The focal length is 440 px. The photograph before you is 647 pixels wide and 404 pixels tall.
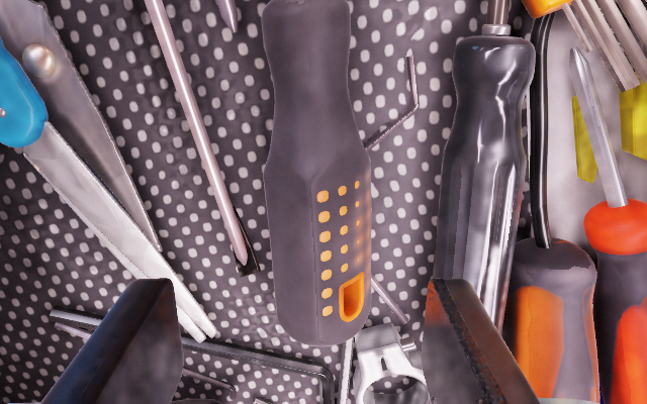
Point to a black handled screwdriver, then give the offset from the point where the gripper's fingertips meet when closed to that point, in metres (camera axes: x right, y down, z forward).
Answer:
[486,223], offset (0.051, -0.015, 0.039)

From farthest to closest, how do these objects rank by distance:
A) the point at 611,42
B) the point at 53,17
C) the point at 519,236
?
the point at 519,236, the point at 53,17, the point at 611,42

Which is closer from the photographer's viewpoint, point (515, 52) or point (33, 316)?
point (515, 52)

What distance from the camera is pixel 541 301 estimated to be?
5.34 inches

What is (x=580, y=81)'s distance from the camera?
5.08 inches

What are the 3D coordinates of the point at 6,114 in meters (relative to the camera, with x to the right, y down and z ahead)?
(-0.086, -0.024, 0.120)

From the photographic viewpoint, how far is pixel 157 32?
0.381 feet

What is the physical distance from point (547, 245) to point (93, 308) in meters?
0.161

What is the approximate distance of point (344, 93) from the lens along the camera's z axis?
117 millimetres

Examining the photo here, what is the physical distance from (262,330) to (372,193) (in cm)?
6.9

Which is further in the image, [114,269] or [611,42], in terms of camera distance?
[114,269]

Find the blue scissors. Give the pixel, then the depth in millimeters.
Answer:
[112, 228], 139 millimeters

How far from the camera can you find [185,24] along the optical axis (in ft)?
0.419

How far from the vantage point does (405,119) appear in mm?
136

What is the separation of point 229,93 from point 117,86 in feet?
0.111

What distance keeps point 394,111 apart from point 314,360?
0.101 m

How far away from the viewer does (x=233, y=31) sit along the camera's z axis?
0.125m

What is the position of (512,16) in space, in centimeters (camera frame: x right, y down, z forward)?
(5.4, -5.3, 12.7)

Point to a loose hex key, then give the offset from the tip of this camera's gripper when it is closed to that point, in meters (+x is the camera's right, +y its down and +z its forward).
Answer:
[416,103], offset (0.032, -0.051, 0.047)

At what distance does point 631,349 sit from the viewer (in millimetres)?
143
